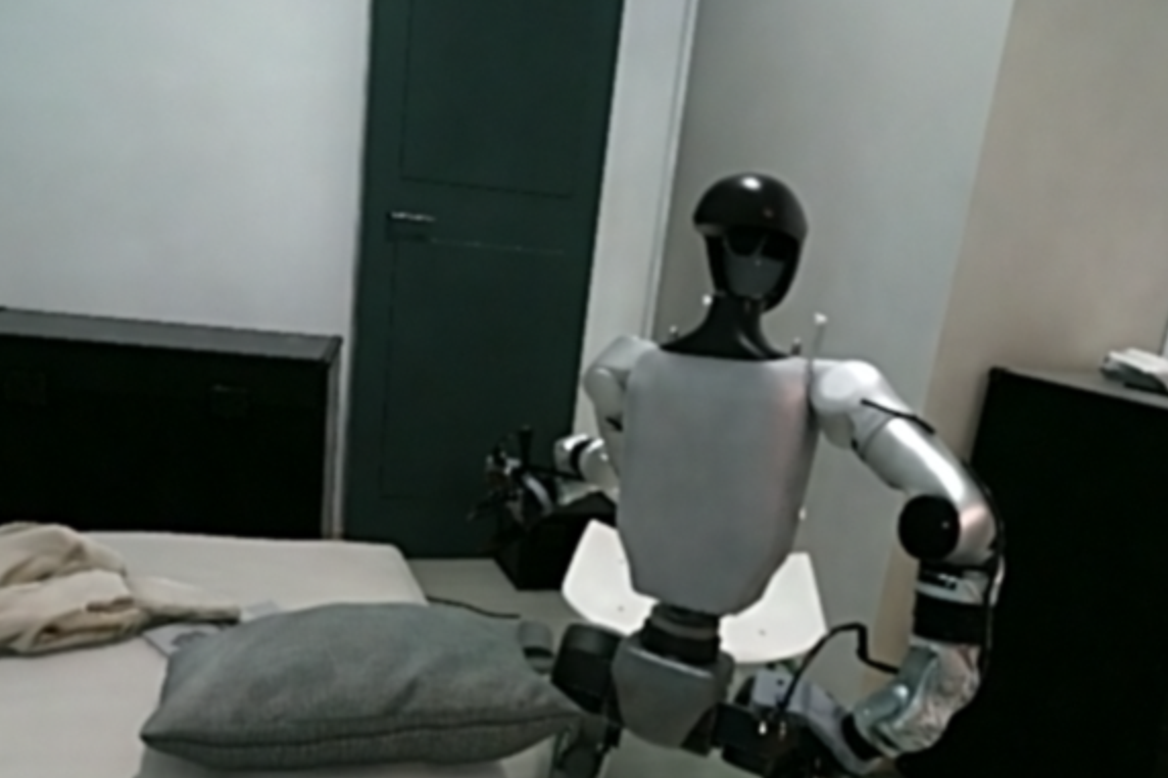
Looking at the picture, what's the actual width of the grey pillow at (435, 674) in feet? About 0.6 ft.
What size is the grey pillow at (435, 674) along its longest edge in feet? Somewhere around 1.3 ft.
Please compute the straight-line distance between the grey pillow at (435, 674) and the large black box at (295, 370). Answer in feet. About 4.3 ft, straight-line.
